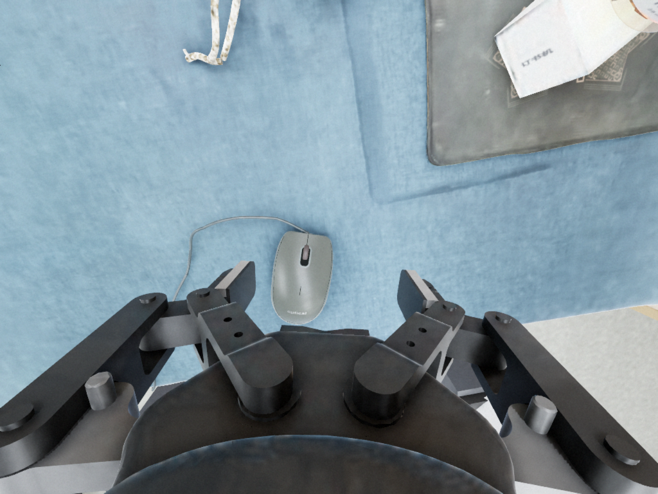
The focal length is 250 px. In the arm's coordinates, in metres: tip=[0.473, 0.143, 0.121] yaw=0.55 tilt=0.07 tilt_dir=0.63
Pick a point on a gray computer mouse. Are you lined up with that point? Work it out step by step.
Gray computer mouse: at (298, 273)
Spot straight below the gripper: (322, 229)
Error right in the picture: about -0.022 m
Error up in the picture: about -0.037 m
Picture right, in the arm's axes = (cos(yaw), sin(yaw)) = (cos(0.55), sin(0.55)) = (0.853, 0.523)
Picture up, in the arm's axes = (-sin(yaw), cos(yaw)) = (-0.523, 0.853)
Move = error right * picture right + error up * picture up = -0.022 * (0.853, 0.523) + (-0.037) * (-0.523, 0.853) = (0.001, -0.043) m
Target = tip + move = (0.473, 0.143) + (0.001, -0.043) = (0.474, 0.100) m
Distance to move = sqrt(0.001^2 + (-0.043)^2) = 0.043 m
Lined up (within 0.02 m)? 0.043 >= 0.02, so no
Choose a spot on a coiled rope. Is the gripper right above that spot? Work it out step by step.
Coiled rope: at (215, 6)
Spot straight below the gripper: (322, 229)
Error right in the picture: about -0.078 m
Error up in the picture: about 0.159 m
Picture right, in the arm's axes = (cos(yaw), sin(yaw)) = (cos(0.55), sin(0.55)) = (0.853, 0.523)
Picture up, in the arm's axes = (-sin(yaw), cos(yaw)) = (-0.523, 0.853)
Move = error right * picture right + error up * picture up = -0.078 * (0.853, 0.523) + 0.159 * (-0.523, 0.853) = (-0.150, 0.095) m
Target = tip + move = (0.473, 0.143) + (-0.150, 0.095) = (0.323, 0.238) m
Distance to move = sqrt((-0.150)^2 + 0.095^2) = 0.178 m
Lined up (within 0.02 m)? 0.178 >= 0.02, so no
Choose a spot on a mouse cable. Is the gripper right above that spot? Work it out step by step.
Mouse cable: at (245, 217)
Spot straight below the gripper: (322, 229)
Error right in the picture: about -0.074 m
Error up in the picture: about 0.013 m
Picture right, in the arm's axes = (cos(yaw), sin(yaw)) = (cos(0.55), sin(0.55)) = (0.853, 0.523)
Picture up, in the arm's axes = (-sin(yaw), cos(yaw)) = (-0.523, 0.853)
Move = error right * picture right + error up * picture up = -0.074 * (0.853, 0.523) + 0.013 * (-0.523, 0.853) = (-0.070, -0.028) m
Target = tip + move = (0.473, 0.143) + (-0.070, -0.028) = (0.403, 0.115) m
Distance to move = sqrt((-0.070)^2 + (-0.028)^2) = 0.075 m
Lined up (within 0.02 m)? 0.075 >= 0.02, so no
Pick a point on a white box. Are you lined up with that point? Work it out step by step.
White box: at (556, 58)
Spot straight below the gripper: (322, 229)
Error right in the picture: about 0.167 m
Error up in the picture: about 0.148 m
Picture right, in the arm's axes = (cos(yaw), sin(yaw)) = (cos(0.55), sin(0.55)) = (0.853, 0.523)
Picture up, in the arm's axes = (-sin(yaw), cos(yaw)) = (-0.523, 0.853)
Move = error right * picture right + error up * picture up = 0.167 * (0.853, 0.523) + 0.148 * (-0.523, 0.853) = (0.065, 0.214) m
Target = tip + move = (0.473, 0.143) + (0.065, 0.214) = (0.538, 0.357) m
Distance to move = sqrt(0.065^2 + 0.214^2) = 0.224 m
Lined up (within 0.02 m)? 0.224 >= 0.02, so no
